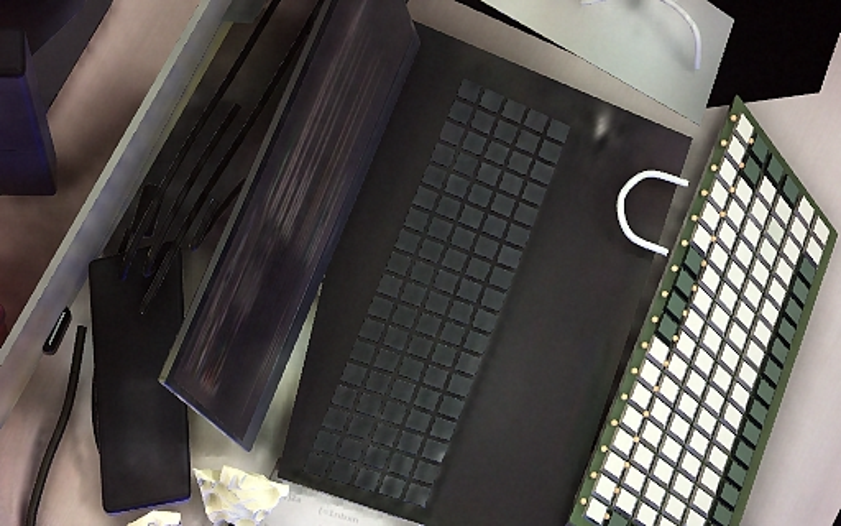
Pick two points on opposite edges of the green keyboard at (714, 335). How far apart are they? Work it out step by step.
Physical size ≈ 12.0 cm
Endpoints: (649, 309), (793, 366)
Size in pixels = sqrt((793 - 649)^2 + (366 - 309)^2) = 155 px
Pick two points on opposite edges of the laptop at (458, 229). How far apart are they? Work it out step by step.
Physical size ≈ 36.5 cm
Endpoints: (340, 499), (529, 69)
Size in pixels = sqrt((529 - 340)^2 + (499 - 69)^2) = 470 px
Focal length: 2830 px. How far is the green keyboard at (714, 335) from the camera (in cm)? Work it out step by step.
Depth = focal length * physical size / size in pixels = 2830 * 12.0 / 155 = 219.1 cm
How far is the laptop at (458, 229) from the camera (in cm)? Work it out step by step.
Depth = focal length * physical size / size in pixels = 2830 * 36.5 / 470 = 219.8 cm
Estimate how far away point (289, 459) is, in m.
2.125
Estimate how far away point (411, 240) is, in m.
2.164
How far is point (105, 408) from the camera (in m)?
2.115
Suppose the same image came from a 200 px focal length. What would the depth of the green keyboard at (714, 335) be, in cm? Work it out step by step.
Depth = focal length * physical size / size in pixels = 200 * 12.0 / 155 = 15.5 cm
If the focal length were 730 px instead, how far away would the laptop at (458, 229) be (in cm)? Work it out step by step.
Depth = focal length * physical size / size in pixels = 730 * 36.5 / 470 = 56.7 cm
